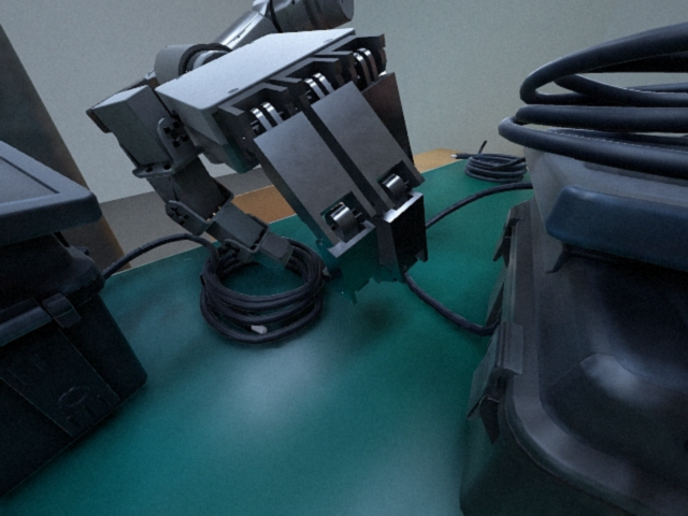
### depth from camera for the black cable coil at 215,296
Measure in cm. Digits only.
20.0

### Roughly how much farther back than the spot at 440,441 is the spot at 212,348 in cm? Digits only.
4.5

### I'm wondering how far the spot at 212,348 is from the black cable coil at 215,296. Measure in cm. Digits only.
3.7

